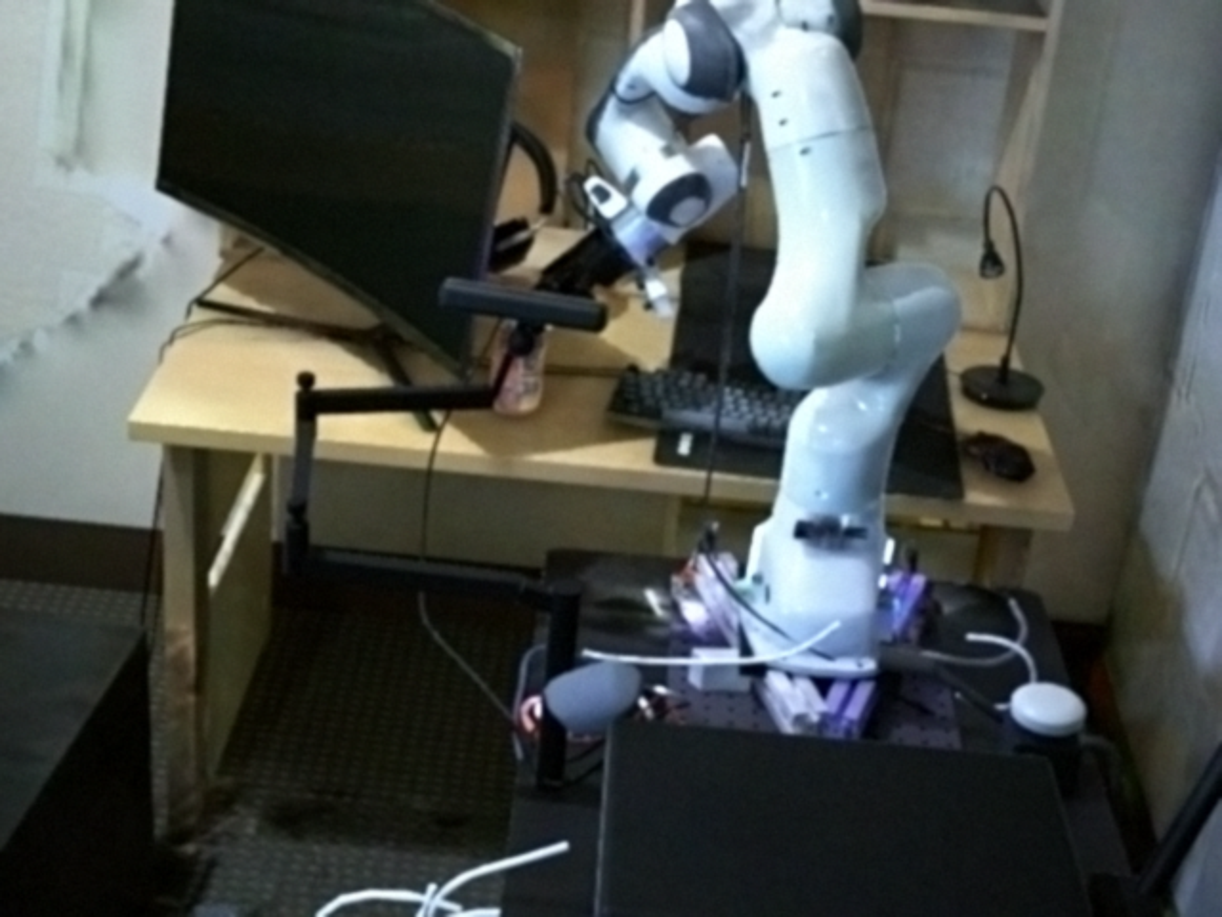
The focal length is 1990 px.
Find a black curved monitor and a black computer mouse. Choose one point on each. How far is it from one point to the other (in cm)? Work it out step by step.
Black curved monitor: at (275, 127), depth ≈ 270.5 cm
Black computer mouse: at (1009, 461), depth ≈ 260.1 cm
Offset in the image plane ≈ 107.7 cm
Depth offset = 270.5 − 260.1 = 10.4 cm
Straight-line distance = √(offset in the image plane² + depth offset²) = √(107.7² + 10.4²) = 108.2 cm
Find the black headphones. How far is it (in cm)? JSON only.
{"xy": [508, 234], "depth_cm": 278.6}
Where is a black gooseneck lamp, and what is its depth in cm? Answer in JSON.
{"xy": [1014, 388], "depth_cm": 283.1}
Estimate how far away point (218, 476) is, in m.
2.940
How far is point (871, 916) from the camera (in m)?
1.603
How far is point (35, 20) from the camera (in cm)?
320.3
